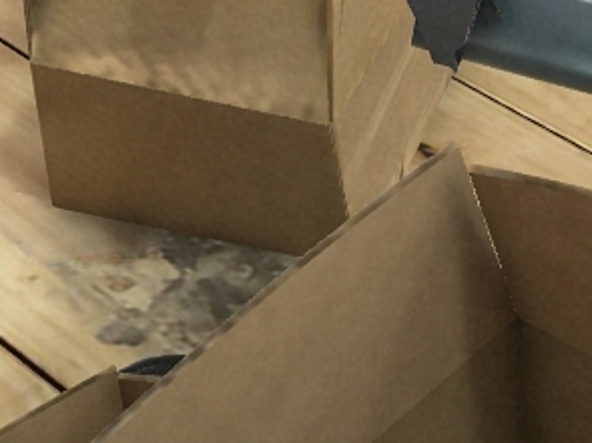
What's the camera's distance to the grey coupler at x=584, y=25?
0.430 metres
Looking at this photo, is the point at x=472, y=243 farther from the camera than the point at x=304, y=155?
no
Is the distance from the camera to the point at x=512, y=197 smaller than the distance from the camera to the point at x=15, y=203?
yes
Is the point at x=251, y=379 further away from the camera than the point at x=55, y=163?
no
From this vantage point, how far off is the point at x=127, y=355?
0.682 metres
